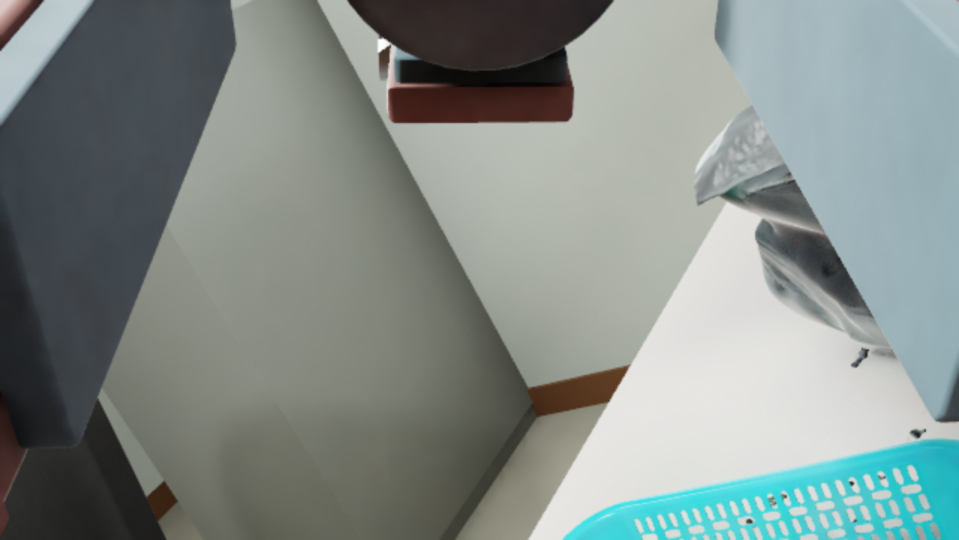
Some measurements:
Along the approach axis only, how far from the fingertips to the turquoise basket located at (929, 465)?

21.9 centimeters.

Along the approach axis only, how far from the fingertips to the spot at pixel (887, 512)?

21.8 centimeters.

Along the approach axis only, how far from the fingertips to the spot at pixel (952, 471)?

21.2 centimeters.

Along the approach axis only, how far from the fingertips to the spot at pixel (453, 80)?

0.5 centimeters.

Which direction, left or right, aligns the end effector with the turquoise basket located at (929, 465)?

Right.

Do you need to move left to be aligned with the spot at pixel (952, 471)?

No.

